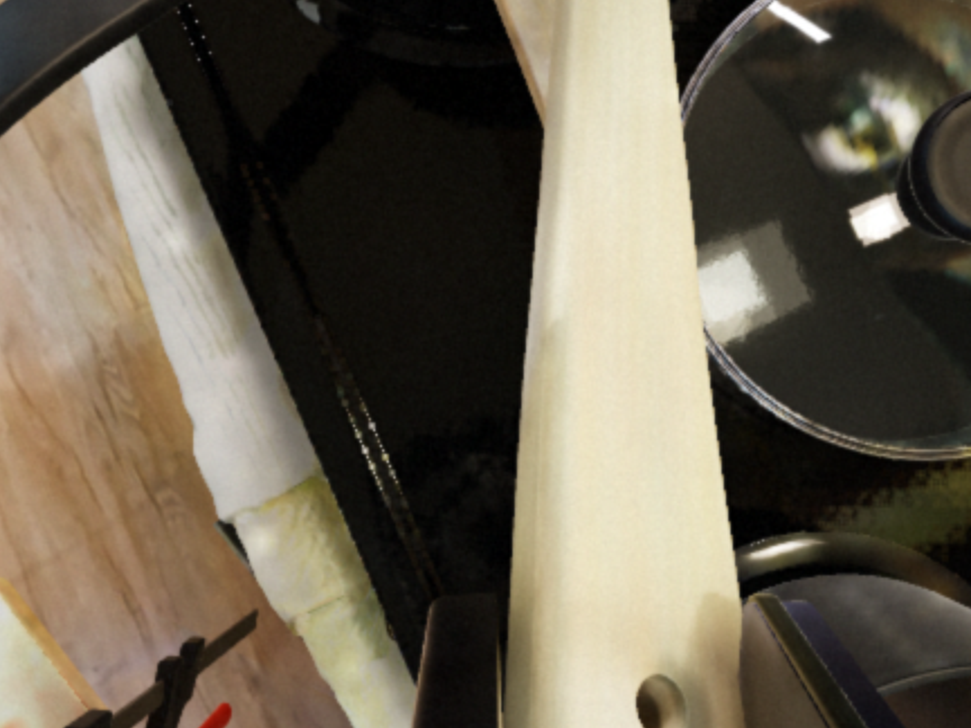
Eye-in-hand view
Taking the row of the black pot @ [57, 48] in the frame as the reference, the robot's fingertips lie below it.
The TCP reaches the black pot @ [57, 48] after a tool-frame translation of 152 mm left, 91 mm up and 192 mm forward.
